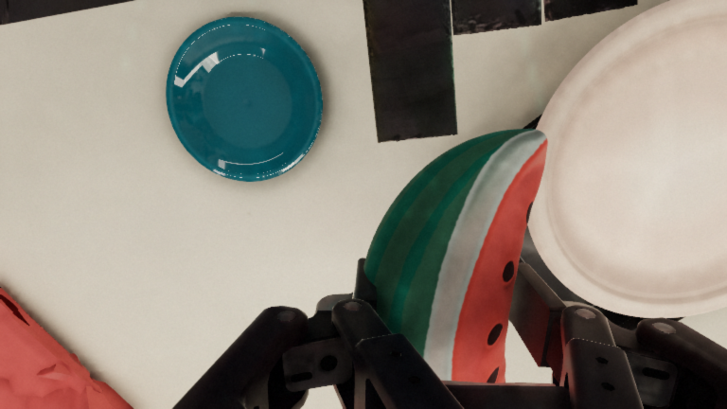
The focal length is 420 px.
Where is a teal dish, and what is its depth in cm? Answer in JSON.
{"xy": [220, 103], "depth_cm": 26.4}
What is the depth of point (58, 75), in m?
0.27
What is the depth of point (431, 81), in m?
0.25
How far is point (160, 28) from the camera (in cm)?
25.8
